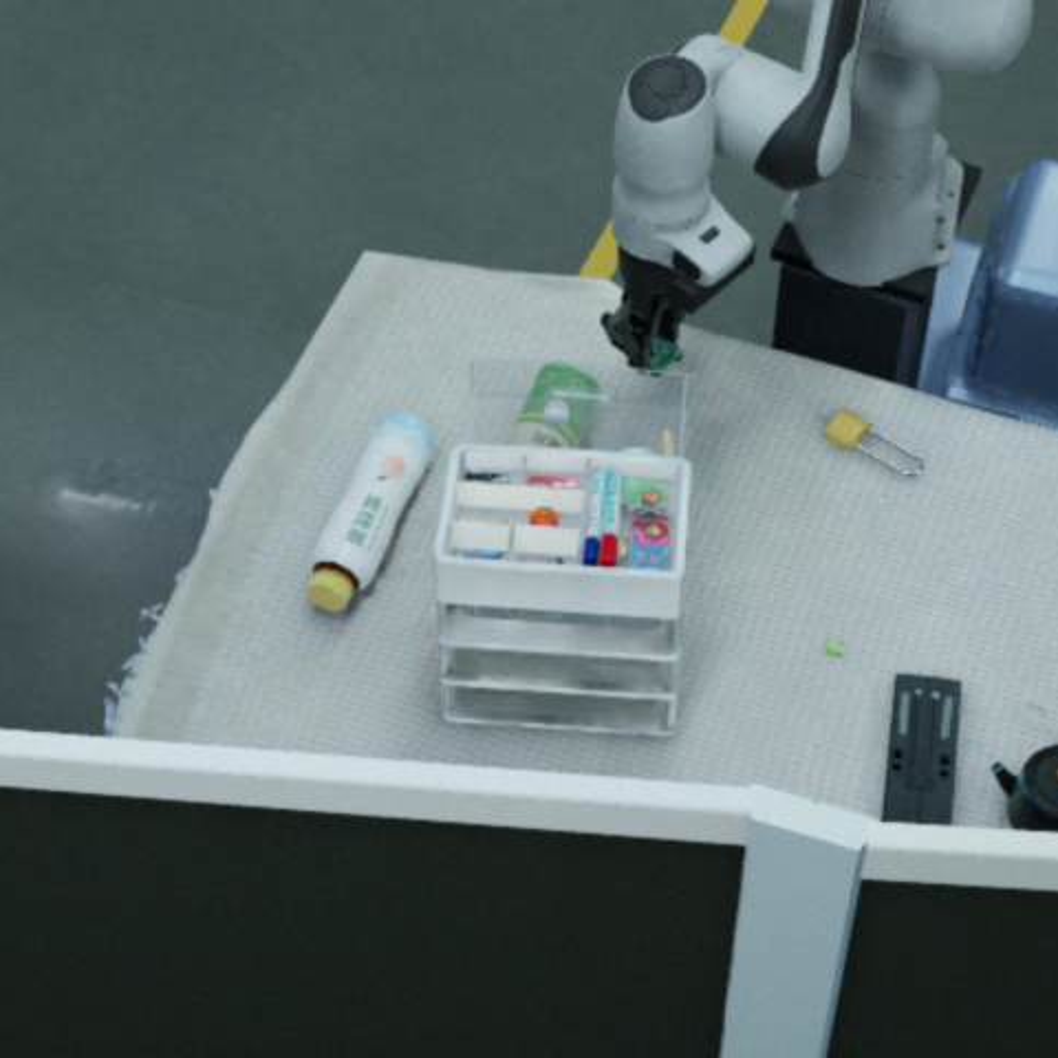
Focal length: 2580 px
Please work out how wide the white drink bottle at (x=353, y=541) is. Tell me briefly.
0.05 m
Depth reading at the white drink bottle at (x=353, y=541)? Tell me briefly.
Looks like 2.42 m.
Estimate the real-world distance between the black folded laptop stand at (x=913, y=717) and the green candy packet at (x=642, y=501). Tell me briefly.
It comes to 0.33 m.
